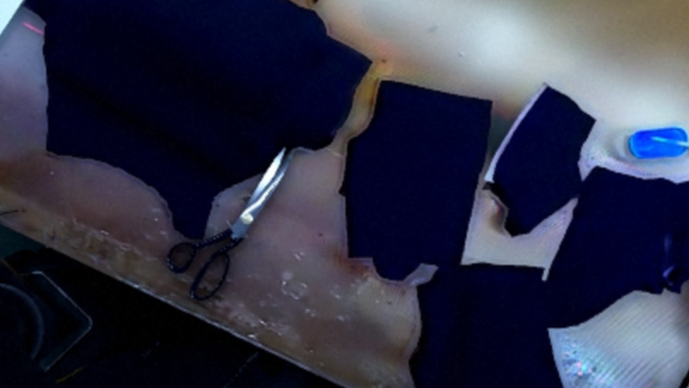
**Question:** How far back from the lens is the surface at <619, 274>? Round it.
**Answer:** 104 centimeters

**Question:** What's the z-distance of the dark blue fabric at <206, 98> from the camera? Round it.
**Answer:** 108 centimeters

**Question:** Depth to the surface at <659, 205>, please. Round it.
**Answer:** 105 centimeters

**Question:** What is the distance between the surface at <607, 76> and the dark blue fabric at <206, 98>, measured point to point? Round it.
**Answer:** 71 centimeters

**Question:** Report the depth value at the surface at <113, 308>. Round it.
**Answer:** 114 centimeters

**Question:** How far is the surface at <628, 221> away from the surface at <619, 274>? Round it.
**Answer:** 10 centimeters

**Question:** Please report the distance between the lens and the surface at <628, 221>. Round it.
**Answer:** 105 centimeters

